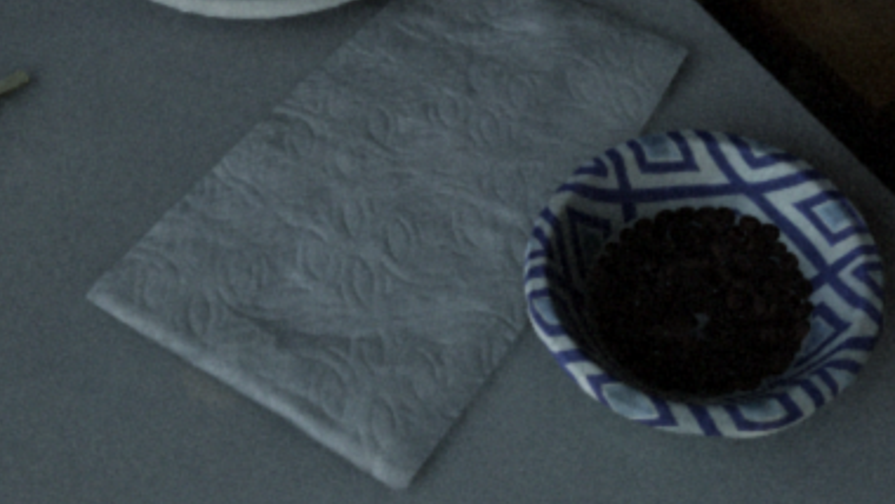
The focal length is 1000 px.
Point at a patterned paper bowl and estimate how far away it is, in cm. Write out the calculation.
Location: (554, 304)
Endpoints: (525, 263), (887, 303)
Size in the image = √((887 − 525)² + (303 − 263)²) = 364 px
Actual size ≈ 14.9 cm
Distance from the camera = focal length × actual size ÷ size in the image = 1000 × 14.9 ÷ 364 = 40.9 cm
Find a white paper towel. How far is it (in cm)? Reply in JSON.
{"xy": [352, 267], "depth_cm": 46.2}
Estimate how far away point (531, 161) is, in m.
0.495
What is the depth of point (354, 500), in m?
0.402
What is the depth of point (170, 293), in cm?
45.4
